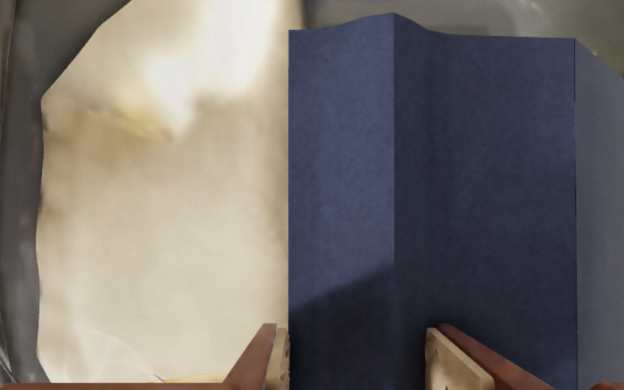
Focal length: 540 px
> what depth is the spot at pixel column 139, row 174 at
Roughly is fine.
about 21 centimeters
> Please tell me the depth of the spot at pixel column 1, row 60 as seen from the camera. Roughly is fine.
about 21 centimeters
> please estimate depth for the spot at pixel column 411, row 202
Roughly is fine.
about 11 centimeters
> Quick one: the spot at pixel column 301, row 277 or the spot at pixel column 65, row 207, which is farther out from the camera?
the spot at pixel column 65, row 207
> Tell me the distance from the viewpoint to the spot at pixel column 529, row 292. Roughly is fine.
about 13 centimeters
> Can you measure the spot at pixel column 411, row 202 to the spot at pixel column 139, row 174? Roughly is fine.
about 13 centimeters
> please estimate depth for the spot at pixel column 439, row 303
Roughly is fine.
about 12 centimeters
